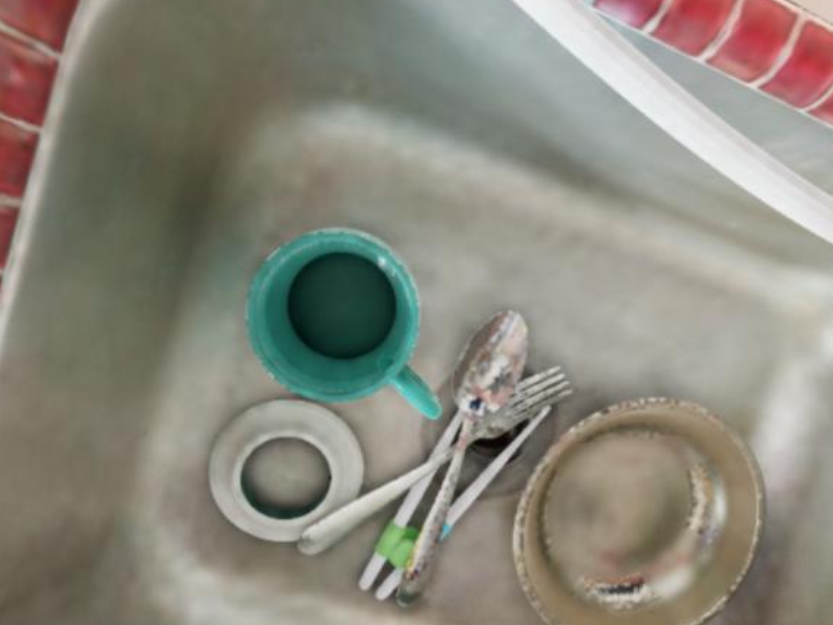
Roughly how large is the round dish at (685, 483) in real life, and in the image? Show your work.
Real span ≈ 16.2 cm
Edge pixels: (544, 621), (736, 429)
Span in the image = √((736 - 544)² + (621 - 429)²) = 272 px
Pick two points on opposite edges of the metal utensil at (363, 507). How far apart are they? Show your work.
Real span ≈ 11.1 cm
Edge pixels: (299, 550), (456, 446)
Span in the image = √((456 - 299)² + (550 - 446)²) = 188 px
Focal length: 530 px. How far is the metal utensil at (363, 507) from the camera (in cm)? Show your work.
Distance = focal length · real span / span in the image = 530 · 11.1 / 188 = 31.3 cm
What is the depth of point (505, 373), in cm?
31.2
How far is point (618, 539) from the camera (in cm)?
35.1
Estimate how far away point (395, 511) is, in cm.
33.0
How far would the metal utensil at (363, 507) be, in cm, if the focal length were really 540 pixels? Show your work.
Distance = focal length · real span / span in the image = 540 · 11.1 / 188 = 31.9 cm
